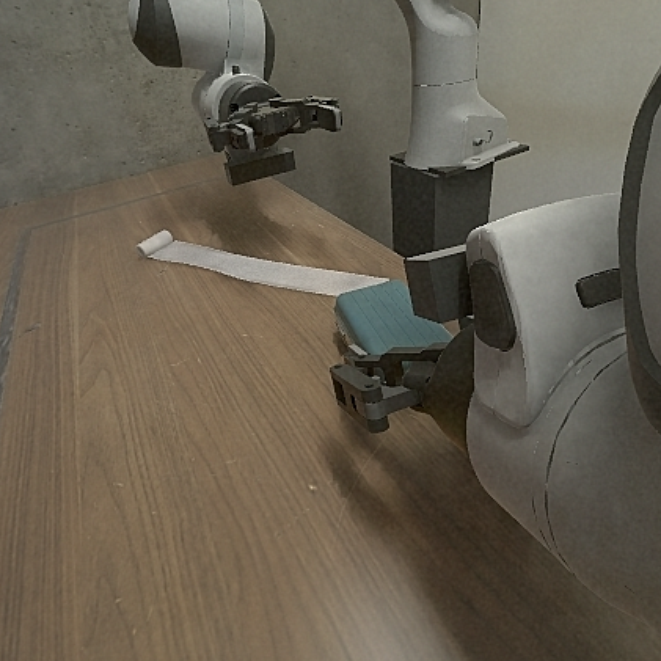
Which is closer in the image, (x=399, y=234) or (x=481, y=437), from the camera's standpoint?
(x=481, y=437)

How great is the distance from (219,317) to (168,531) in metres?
0.24

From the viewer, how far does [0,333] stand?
0.51m

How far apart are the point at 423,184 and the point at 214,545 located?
2.364 ft

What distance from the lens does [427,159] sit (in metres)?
0.79

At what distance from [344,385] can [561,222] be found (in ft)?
0.48

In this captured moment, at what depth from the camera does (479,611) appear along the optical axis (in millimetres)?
236

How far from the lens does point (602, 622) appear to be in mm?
228

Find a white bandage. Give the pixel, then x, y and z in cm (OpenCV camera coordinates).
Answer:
(208,255), at (-17.8, -11.1, 61.1)

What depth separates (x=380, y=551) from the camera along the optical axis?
264 millimetres

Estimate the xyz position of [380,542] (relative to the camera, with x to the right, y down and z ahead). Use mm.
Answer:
(29, 125, 268)

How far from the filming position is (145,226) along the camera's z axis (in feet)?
2.43

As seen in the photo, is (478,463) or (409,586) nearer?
(478,463)

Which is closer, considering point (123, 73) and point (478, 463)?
point (478, 463)

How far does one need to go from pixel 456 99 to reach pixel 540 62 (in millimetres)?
593

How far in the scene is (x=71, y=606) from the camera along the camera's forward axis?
255 millimetres

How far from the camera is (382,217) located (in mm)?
1466

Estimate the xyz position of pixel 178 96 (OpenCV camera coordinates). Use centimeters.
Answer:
(-37.2, -57.2, 100.2)
